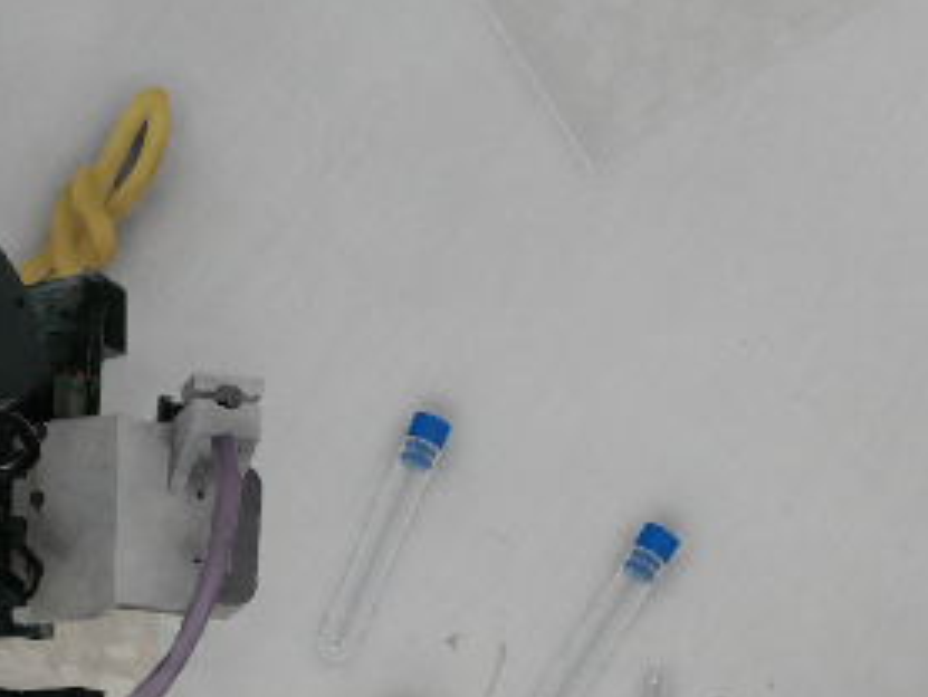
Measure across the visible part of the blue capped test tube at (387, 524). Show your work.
Real span ~ 7.7 cm
Endpoints: (330, 659), (424, 439)
Span in pixels = sqrt((424 - 330)**2 + (659 - 439)**2) = 239 px
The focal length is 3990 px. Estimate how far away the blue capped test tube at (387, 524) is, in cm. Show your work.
Depth = focal length * real span / span in pixels = 3990 * 7.7 / 239 = 128.5 cm
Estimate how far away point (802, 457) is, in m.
1.282
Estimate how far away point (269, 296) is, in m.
1.301
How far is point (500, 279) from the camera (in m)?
1.297
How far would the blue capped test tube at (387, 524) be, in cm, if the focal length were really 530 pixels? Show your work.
Depth = focal length * real span / span in pixels = 530 * 7.7 / 239 = 17.1 cm
